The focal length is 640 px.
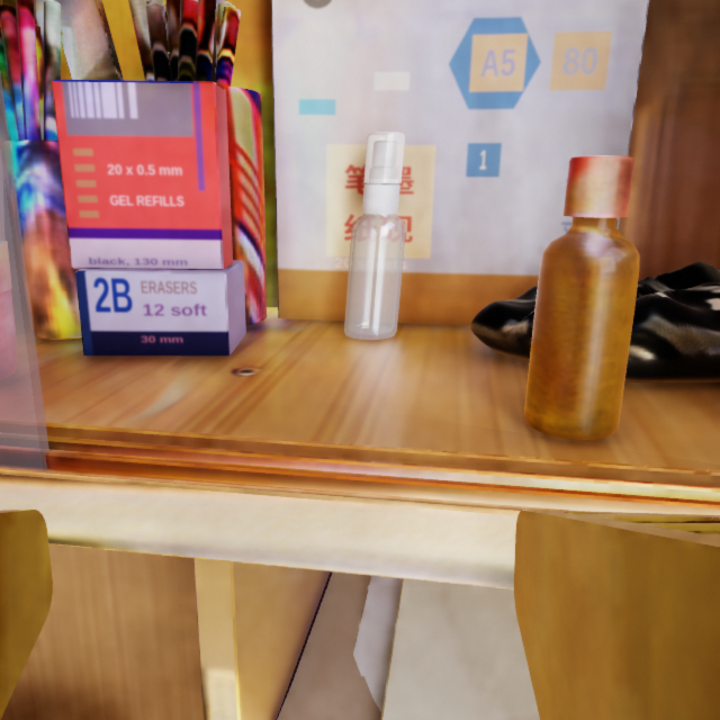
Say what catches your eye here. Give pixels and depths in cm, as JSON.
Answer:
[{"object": "small spray bottle", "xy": [375, 243], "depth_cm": 33.2}]

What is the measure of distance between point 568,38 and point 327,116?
0.13 meters

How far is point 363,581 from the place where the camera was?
0.47m

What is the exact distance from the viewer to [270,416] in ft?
0.78

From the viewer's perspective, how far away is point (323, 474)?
17.9 centimetres

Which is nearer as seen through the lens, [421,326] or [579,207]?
[579,207]

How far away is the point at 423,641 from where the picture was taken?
0.39 m

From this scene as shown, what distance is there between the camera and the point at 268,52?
15.76 inches

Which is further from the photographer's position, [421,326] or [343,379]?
[421,326]

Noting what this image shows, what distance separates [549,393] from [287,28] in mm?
259

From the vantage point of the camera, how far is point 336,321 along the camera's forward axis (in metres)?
0.40

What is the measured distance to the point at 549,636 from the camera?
72 millimetres

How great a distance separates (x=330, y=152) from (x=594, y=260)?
21.1cm

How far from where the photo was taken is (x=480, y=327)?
1.038 ft

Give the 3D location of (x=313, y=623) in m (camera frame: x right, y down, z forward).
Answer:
(-0.031, 0.176, 0.428)

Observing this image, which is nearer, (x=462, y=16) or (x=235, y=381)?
(x=235, y=381)

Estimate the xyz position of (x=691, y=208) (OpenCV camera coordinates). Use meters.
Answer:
(0.200, -0.091, 0.387)

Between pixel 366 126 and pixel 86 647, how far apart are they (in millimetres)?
484
